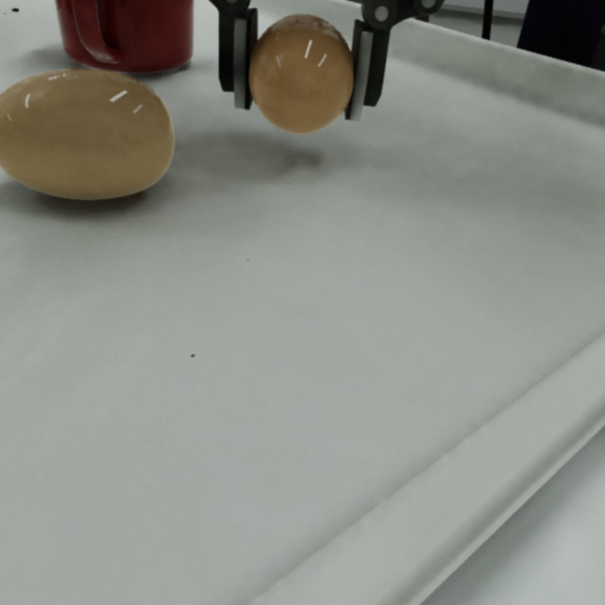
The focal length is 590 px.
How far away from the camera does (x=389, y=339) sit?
16.4 centimetres

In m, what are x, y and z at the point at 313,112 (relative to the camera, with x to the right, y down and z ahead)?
(0.004, -0.073, 0.227)

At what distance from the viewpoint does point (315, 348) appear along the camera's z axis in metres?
0.16

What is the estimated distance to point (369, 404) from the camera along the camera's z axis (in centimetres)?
14.3

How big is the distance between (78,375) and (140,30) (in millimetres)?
261

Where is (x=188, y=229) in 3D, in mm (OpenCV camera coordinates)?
(-40, -25, 206)

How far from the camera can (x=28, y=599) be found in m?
0.10

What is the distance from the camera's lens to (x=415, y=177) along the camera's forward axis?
10.29 inches

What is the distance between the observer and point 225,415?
5.39 inches

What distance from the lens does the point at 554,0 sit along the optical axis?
1.810 feet

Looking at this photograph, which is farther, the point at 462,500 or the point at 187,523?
the point at 187,523

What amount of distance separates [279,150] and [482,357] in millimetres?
154

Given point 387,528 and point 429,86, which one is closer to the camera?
point 387,528

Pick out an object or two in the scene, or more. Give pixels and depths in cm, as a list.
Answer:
- egg (288, 52): 22.2 cm

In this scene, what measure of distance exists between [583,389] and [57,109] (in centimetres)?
17.1

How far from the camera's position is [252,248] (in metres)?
0.20

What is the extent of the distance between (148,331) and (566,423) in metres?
0.10

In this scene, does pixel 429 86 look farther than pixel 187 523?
Yes
